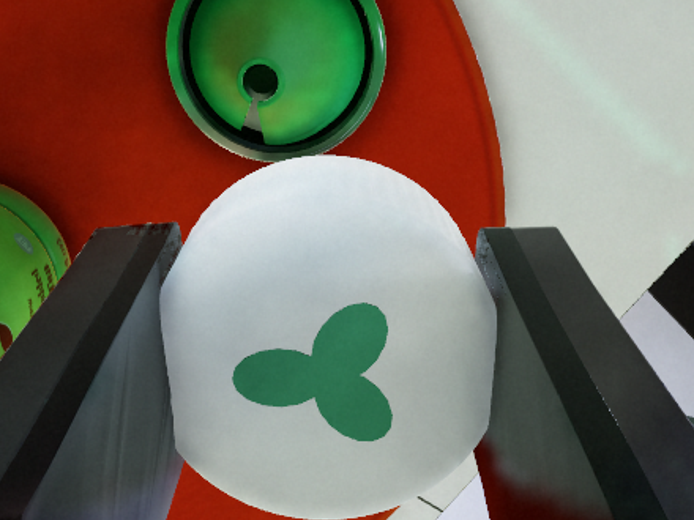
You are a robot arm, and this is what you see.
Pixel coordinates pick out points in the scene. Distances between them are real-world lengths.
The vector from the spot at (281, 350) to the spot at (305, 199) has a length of 1.3 cm.
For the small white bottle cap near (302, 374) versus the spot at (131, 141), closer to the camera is the small white bottle cap near (302, 374).
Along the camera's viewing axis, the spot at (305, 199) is 5.8 cm out.
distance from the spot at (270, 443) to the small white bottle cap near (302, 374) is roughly 0.7 cm
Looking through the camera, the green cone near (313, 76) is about 20.3 cm away.
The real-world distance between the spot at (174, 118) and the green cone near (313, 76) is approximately 7.3 cm.
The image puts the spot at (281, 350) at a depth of 6.1 cm.
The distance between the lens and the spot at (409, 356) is 6.2 cm.
